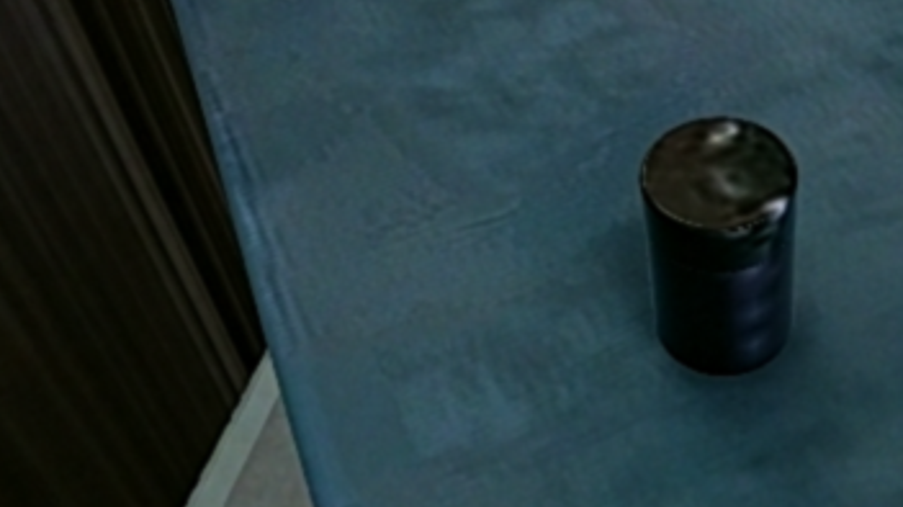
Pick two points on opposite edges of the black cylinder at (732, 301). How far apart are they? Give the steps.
True size ~ 3.4 cm
Edges: (653, 307), (794, 297)
Size in the image = sqrt((794 - 653)**2 + (307 - 297)**2) = 141 px
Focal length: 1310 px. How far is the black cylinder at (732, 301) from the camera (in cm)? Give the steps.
Depth = focal length * true size / size in the image = 1310 * 3.4 / 141 = 31.6 cm
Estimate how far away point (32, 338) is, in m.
0.840
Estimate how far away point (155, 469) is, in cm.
100.2
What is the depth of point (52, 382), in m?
0.866
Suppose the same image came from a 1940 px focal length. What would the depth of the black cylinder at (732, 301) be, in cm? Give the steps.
Depth = focal length * true size / size in the image = 1940 * 3.4 / 141 = 46.8 cm
